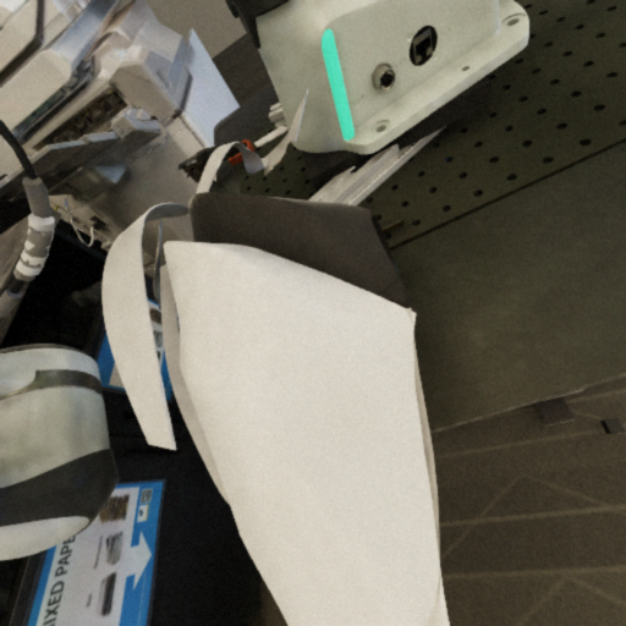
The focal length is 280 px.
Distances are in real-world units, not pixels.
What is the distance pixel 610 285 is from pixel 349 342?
0.191 m

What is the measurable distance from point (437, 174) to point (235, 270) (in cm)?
24.2

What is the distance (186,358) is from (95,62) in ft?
3.479

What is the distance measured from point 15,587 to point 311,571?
69.4cm

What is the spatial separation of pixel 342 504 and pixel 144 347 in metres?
0.081

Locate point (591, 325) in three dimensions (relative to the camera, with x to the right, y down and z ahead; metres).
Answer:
(0.163, 0.007, 0.165)

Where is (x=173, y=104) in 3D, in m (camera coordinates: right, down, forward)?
(-0.384, -0.572, 0.774)

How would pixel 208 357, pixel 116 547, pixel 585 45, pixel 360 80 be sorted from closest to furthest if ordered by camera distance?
1. pixel 208 357
2. pixel 360 80
3. pixel 585 45
4. pixel 116 547

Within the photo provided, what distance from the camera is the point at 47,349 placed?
0.920 ft

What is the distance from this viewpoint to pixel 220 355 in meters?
0.086

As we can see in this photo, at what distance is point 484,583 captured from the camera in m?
0.703

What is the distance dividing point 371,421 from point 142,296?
0.092m

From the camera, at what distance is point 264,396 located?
0.080 m

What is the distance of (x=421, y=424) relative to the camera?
0.263 feet

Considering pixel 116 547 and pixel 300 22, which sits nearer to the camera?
pixel 300 22

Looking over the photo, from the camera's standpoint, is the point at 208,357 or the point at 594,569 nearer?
the point at 208,357

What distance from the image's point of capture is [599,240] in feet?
0.596

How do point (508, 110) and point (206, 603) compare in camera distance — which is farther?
point (206, 603)

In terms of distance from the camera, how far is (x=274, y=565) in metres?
0.082

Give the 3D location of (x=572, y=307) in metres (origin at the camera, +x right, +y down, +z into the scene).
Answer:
(0.159, -0.003, 0.172)

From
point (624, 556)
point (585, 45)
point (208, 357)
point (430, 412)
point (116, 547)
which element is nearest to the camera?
point (208, 357)

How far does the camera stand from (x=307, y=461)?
7.5 cm

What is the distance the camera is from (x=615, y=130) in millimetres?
204
